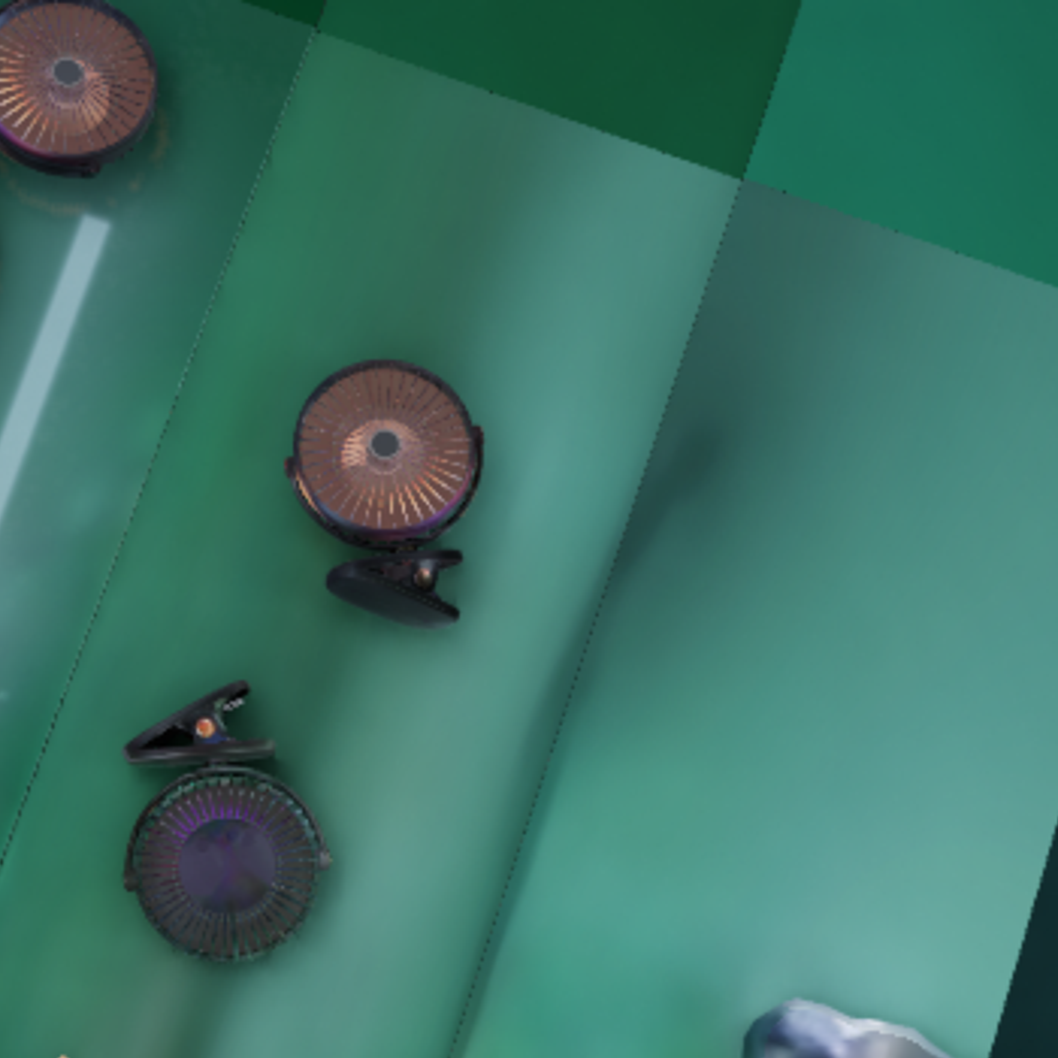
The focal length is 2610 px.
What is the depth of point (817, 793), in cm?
215.5
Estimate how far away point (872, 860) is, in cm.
215.0
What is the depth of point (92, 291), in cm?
216.7
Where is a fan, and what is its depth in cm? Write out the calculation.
Position in the image: (355, 479)
Edge pixels: (360, 607), (400, 360)
Size in the image = sqrt((400 - 360)^2 + (607 - 360)^2) = 250 px
Physical size: about 20.8 cm
Distance from the camera = focal length * physical size / size in the image = 2610 * 20.8 / 250 = 217.2 cm
